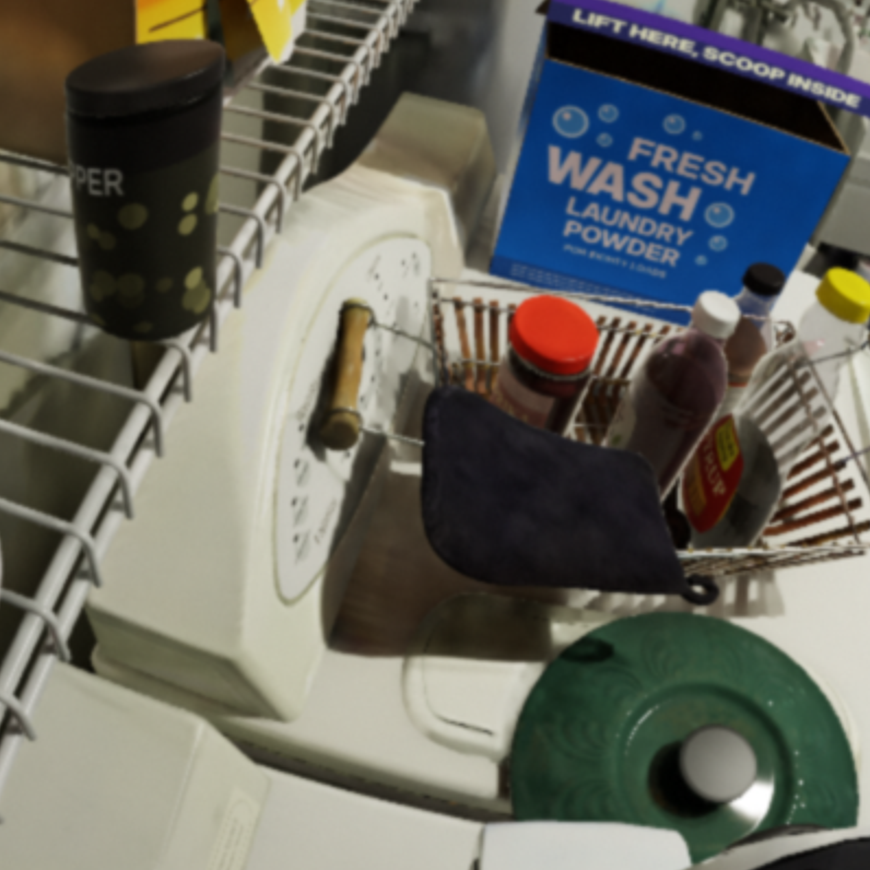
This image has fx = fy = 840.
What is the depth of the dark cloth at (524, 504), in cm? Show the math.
Physical size: about 16.7 cm
Opposite edges: (422, 466), (681, 562)
Size in pixels = sqrt((681 - 422)^2 + (562 - 466)^2) = 276 px
Depth = focal length * physical size / size in pixels = 840 * 16.7 / 276 = 50.8 cm
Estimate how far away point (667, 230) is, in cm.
74.8
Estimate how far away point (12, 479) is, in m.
0.78
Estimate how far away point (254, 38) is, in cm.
37.4
